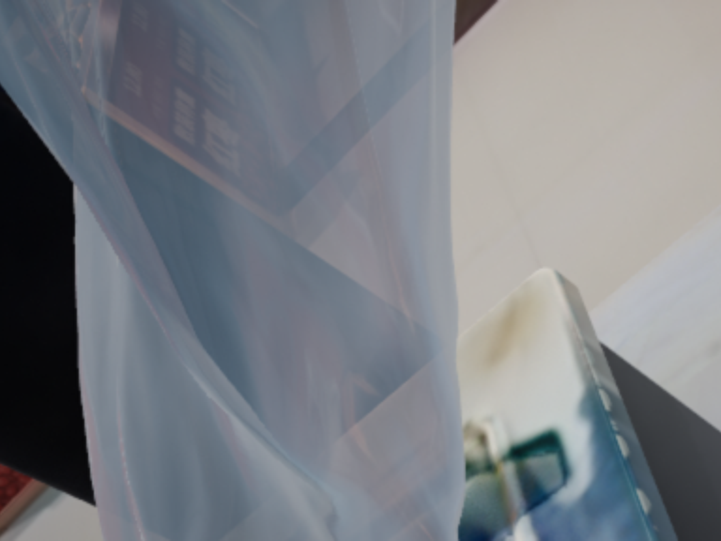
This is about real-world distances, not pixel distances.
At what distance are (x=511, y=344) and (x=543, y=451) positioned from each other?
0.053m

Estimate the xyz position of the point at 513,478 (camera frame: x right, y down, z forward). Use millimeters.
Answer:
(51, 70, 354)

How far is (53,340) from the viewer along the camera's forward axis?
460mm

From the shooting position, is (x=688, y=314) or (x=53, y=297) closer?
(x=53, y=297)

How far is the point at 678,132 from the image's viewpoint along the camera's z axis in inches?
75.03

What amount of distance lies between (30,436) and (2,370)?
42 mm

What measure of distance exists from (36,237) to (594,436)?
0.233m

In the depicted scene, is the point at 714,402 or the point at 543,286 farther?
the point at 714,402

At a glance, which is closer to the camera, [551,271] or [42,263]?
[551,271]

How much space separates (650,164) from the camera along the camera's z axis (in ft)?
6.300

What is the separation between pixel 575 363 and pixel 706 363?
0.195 meters

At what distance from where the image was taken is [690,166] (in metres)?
1.836

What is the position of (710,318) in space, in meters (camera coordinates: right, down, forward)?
(0.181, 0.025, 0.539)

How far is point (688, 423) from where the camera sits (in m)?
0.419

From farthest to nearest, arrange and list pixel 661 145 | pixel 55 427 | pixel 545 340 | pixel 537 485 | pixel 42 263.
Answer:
pixel 661 145 → pixel 55 427 → pixel 42 263 → pixel 545 340 → pixel 537 485

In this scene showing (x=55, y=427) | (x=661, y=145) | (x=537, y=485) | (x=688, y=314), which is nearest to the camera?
(x=537, y=485)

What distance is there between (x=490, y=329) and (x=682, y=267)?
21.2cm

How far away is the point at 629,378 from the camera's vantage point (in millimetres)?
403

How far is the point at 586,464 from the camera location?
1.088 ft

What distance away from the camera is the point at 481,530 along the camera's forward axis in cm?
35.7

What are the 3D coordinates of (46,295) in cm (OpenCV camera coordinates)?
(-13.1, 1.1, 44.5)

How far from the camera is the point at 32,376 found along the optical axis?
47.1cm

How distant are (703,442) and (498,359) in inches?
3.74
